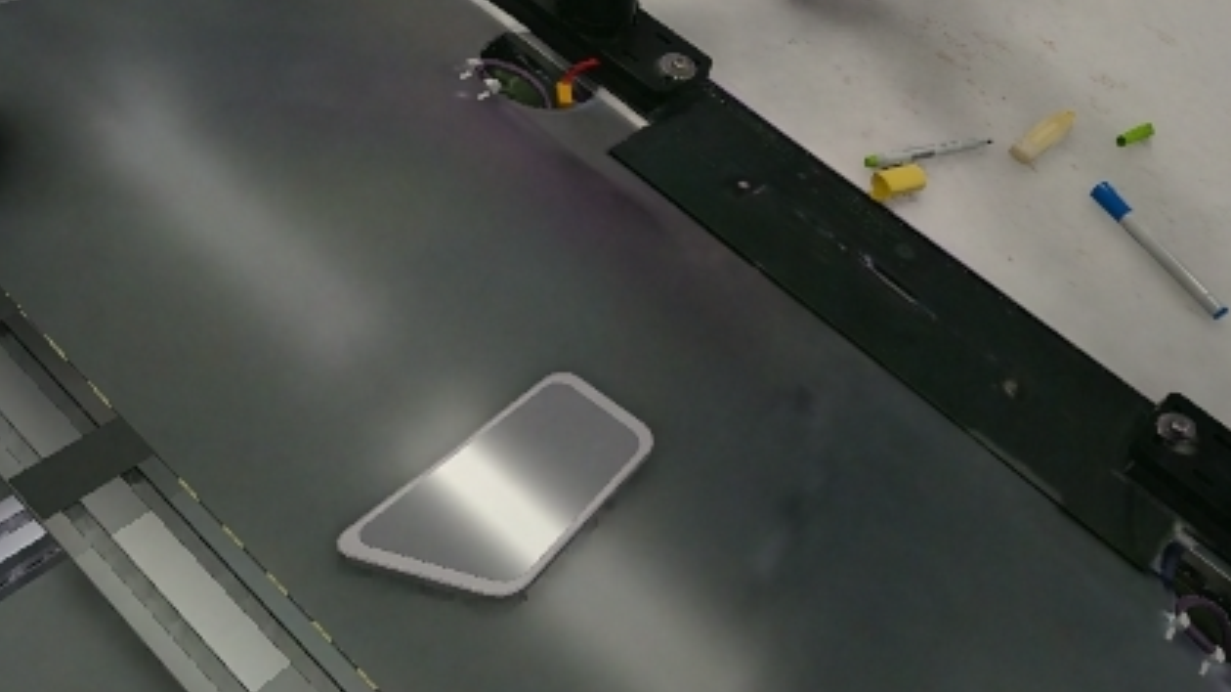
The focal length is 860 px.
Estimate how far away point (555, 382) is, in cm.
50.7
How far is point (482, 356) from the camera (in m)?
0.521
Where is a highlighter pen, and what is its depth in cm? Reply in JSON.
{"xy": [1059, 121], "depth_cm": 75.4}
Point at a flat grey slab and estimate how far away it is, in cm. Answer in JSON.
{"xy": [570, 453], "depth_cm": 48.3}
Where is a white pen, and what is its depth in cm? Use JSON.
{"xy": [1185, 277], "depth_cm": 68.0}
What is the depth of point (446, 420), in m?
0.493
